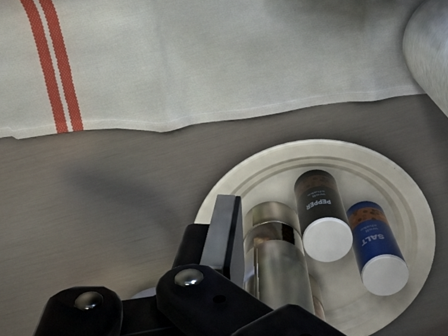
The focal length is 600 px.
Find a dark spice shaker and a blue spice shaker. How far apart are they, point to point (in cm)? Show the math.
Dark spice shaker: at (321, 193), depth: about 50.0 cm
Blue spice shaker: at (386, 260), depth: about 47.4 cm
Offset across the image: about 6.9 cm
Depth offset = 50.0 - 47.4 = 2.6 cm
Distance = sqrt(offset across the image^2 + depth offset^2) = sqrt(6.9^2 + 2.6^2) = 7.4 cm
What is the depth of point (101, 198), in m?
0.551
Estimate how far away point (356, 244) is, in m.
0.509
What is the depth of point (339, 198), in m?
0.507
